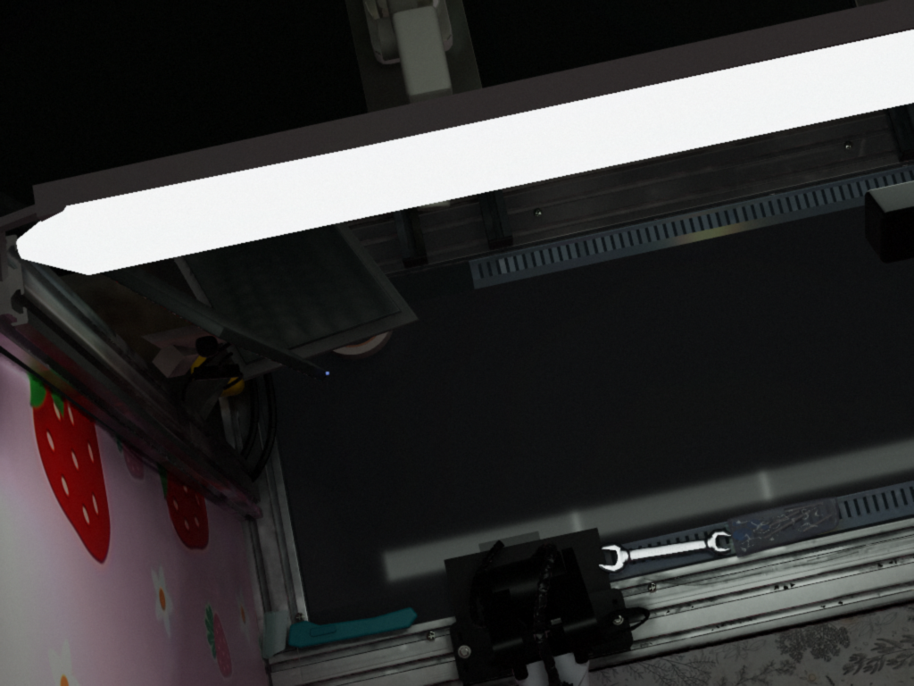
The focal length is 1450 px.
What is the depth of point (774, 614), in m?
1.655
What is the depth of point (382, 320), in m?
1.371
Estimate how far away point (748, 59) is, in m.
0.842
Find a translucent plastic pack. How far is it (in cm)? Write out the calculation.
Position in the image: (807, 520)
Edges: (732, 538), (838, 509)
Apparent size = √((838 − 732)² + (538 − 509)²) = 110 px
Real size ≈ 12.7 cm
Distance = focal length × real size ÷ apparent size = 1450 × 12.7 ÷ 110 = 167.4 cm
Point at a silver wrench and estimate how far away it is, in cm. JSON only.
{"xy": [624, 553], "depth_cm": 166.2}
